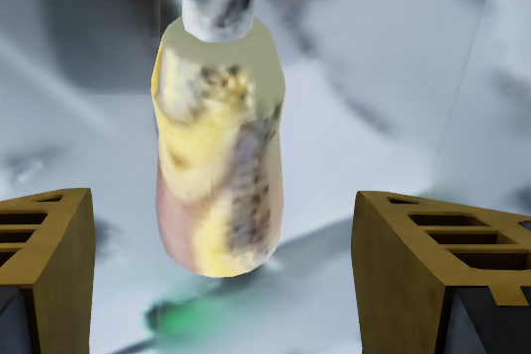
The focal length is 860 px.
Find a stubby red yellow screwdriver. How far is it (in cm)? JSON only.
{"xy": [223, 103], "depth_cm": 16.5}
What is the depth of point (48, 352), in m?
0.11
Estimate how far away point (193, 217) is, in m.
0.18
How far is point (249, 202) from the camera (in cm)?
18.3
